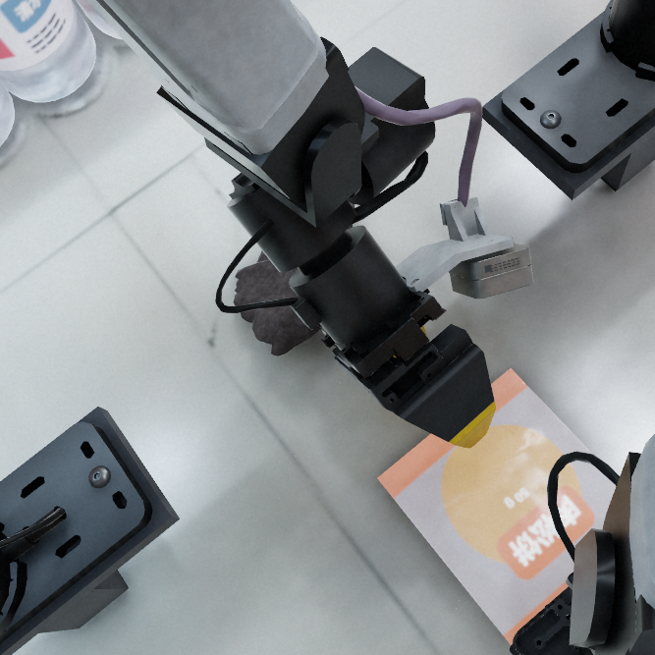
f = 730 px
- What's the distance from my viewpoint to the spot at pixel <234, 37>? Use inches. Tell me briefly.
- Estimated at 10.3 in.
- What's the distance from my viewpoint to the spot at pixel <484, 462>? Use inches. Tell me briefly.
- Estimated at 18.1 in.
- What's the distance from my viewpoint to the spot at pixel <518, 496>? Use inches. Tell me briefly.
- Estimated at 17.6 in.
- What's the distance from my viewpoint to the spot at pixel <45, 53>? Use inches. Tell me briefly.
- Estimated at 24.3 in.
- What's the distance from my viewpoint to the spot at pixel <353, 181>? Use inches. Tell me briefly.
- Estimated at 14.6 in.
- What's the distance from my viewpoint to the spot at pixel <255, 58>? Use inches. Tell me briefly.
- Estimated at 10.8 in.
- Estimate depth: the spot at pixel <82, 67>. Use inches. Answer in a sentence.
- It's roughly 25.7 in from the lens.
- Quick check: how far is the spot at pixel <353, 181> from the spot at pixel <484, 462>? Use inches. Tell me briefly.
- Just about 8.0 in.
